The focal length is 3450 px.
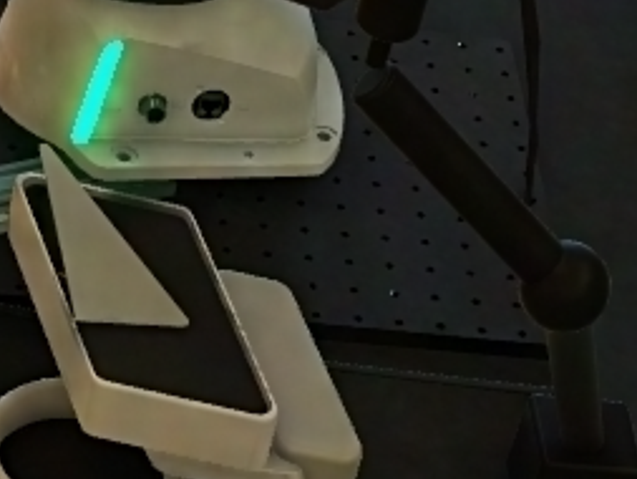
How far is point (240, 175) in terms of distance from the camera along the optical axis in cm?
207.9

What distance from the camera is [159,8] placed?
2.02 metres

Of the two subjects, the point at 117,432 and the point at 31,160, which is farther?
the point at 31,160

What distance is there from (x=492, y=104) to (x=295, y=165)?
7.94 inches

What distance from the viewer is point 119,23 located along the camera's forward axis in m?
2.02

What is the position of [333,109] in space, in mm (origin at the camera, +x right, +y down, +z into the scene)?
(9, -80, 2135)

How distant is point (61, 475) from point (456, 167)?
16.89 inches

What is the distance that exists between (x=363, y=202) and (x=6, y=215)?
0.23 meters

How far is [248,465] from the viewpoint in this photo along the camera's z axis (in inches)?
73.20

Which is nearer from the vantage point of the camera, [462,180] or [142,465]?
[462,180]

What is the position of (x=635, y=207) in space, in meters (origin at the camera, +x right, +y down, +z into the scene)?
(0.203, -0.020, 2.210)

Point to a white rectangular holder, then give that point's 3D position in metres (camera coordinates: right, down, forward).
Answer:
(182, 384), at (-0.073, 0.078, 1.850)

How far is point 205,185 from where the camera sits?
211.5 cm

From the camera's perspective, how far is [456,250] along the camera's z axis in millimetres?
2119

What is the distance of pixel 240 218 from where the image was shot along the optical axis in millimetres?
2099

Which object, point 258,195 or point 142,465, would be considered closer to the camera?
point 142,465

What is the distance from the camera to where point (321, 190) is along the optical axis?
213.5 cm

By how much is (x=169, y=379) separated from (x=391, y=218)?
318 millimetres
